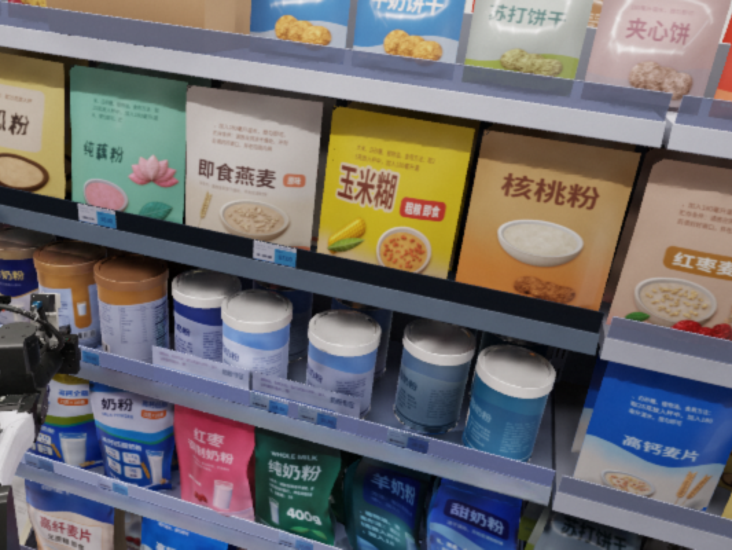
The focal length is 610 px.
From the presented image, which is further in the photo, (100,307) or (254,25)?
(100,307)

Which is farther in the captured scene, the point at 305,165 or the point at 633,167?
the point at 305,165

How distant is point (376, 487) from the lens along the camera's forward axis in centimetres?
118.7

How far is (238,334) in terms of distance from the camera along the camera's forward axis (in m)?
1.088

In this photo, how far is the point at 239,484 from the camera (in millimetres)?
1235

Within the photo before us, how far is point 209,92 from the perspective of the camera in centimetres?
96.4

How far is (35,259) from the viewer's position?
1.154 meters

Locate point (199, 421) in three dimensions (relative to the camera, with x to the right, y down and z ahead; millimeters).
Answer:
(-333, 293, 1222)

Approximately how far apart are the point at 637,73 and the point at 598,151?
4.42 inches

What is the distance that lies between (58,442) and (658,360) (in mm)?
1213

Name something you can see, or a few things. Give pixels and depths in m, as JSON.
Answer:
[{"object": "teal can", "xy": [518, 392], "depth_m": 0.983}, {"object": "grey-blue can", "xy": [425, 407], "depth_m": 1.092}, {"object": "pale blue can", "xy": [253, 332], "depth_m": 1.076}]

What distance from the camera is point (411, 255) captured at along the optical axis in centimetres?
94.7

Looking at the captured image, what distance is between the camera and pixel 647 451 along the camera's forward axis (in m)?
0.969

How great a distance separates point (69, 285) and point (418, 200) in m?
0.700

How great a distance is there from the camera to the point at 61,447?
134.0 cm

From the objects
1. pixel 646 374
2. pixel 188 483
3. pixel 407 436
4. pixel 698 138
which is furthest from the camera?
pixel 188 483

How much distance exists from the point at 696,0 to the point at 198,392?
1.013 m

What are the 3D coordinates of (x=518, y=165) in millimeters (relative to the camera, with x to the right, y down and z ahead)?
(223, -160, 894)
